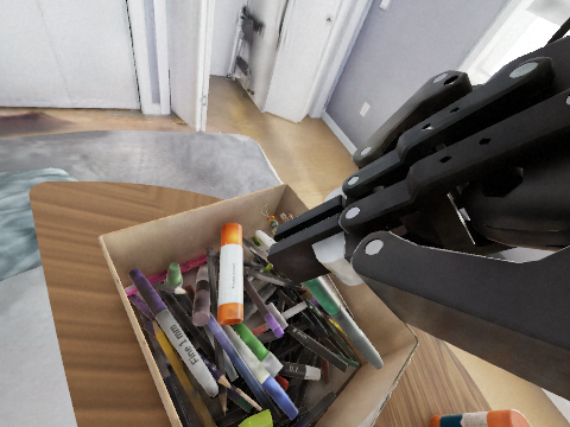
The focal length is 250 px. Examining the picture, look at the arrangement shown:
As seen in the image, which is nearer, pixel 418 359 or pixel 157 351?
pixel 157 351

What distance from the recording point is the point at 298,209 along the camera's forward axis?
319 millimetres

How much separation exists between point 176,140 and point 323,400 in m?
1.216

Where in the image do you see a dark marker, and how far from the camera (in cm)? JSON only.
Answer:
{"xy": [200, 312], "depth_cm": 21.9}

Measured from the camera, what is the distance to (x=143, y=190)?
37.6cm

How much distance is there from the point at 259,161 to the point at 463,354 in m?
1.688

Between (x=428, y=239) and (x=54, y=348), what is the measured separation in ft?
2.187

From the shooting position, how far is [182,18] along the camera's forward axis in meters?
1.558

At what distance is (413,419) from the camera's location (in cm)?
28.6

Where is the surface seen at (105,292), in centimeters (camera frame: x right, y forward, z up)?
(-18.7, 28.2, -8.3)

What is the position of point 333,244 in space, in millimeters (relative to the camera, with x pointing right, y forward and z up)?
(18, 85, -11)

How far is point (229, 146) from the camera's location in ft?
4.311

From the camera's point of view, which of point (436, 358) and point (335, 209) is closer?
point (335, 209)

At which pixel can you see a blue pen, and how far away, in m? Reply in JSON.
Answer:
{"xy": [249, 380], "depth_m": 0.227}

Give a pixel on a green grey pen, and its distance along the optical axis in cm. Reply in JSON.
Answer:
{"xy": [361, 345], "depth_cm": 15.0}

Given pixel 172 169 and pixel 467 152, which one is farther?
pixel 172 169

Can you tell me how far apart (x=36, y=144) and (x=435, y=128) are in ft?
4.302

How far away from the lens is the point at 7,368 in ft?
1.509

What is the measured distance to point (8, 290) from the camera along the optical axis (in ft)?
1.898

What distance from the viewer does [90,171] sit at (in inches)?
37.58
